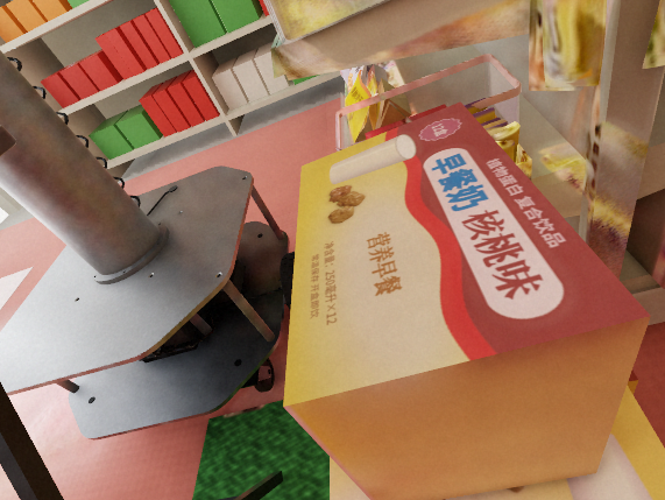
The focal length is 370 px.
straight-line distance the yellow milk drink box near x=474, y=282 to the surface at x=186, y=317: 22 inches
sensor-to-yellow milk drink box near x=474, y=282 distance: 8 inches
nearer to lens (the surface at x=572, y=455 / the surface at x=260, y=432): the surface at x=572, y=455
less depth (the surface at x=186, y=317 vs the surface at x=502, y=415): the surface at x=502, y=415
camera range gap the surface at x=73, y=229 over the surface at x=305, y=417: 21 inches
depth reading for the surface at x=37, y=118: 25 inches
